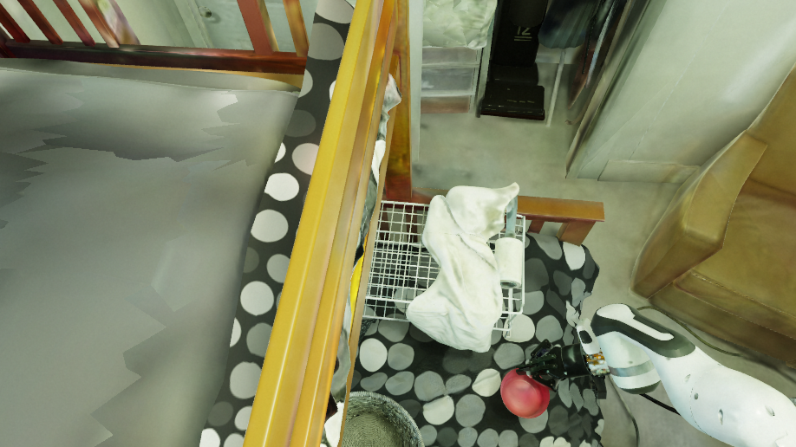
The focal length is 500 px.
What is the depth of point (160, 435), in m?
0.524
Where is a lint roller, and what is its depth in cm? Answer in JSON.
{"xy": [503, 250], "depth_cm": 113.8}
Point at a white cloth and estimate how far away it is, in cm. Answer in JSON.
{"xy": [446, 320], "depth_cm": 117.3}
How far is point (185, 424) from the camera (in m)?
0.534
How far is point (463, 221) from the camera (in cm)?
114.5
